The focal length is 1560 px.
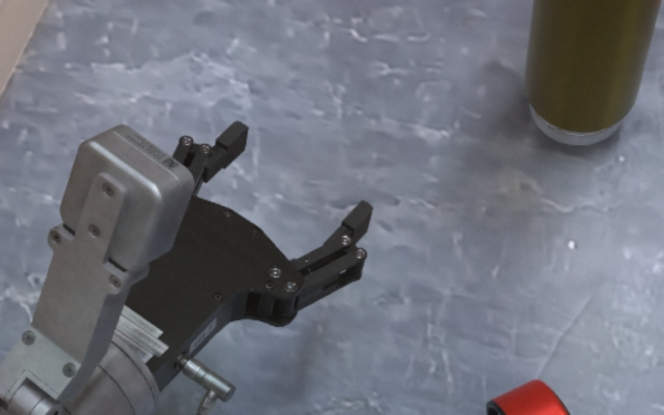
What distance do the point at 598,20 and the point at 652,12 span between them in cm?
3.4

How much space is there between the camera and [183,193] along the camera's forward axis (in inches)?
23.32

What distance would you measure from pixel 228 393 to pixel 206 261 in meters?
0.07

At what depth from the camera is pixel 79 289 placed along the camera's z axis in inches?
24.11

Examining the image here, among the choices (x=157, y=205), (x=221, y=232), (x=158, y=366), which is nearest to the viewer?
(x=157, y=205)

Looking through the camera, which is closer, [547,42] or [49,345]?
[49,345]

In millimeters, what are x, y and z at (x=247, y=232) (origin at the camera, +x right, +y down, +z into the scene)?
(-41, 12, 748)

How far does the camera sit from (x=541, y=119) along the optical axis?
90.5 centimetres

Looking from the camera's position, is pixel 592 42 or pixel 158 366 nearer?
pixel 158 366

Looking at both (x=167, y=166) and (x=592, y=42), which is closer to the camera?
(x=167, y=166)

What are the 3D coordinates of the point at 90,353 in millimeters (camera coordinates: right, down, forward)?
(-97, 58, 626)

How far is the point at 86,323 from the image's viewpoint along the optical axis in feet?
2.02

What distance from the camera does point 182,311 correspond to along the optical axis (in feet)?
2.34

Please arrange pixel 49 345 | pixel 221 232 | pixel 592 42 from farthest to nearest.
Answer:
pixel 592 42
pixel 221 232
pixel 49 345

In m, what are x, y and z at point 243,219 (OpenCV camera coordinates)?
(-0.043, 0.006, 0.752)

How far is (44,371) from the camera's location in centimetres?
62.8

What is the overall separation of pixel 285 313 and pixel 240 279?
0.03m

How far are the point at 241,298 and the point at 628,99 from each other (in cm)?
26.9

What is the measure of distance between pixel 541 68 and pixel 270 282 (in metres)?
0.22

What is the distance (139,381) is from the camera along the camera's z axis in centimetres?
68.1

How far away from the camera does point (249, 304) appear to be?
75.0 centimetres

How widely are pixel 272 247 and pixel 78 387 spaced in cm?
14.2

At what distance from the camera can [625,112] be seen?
2.897ft
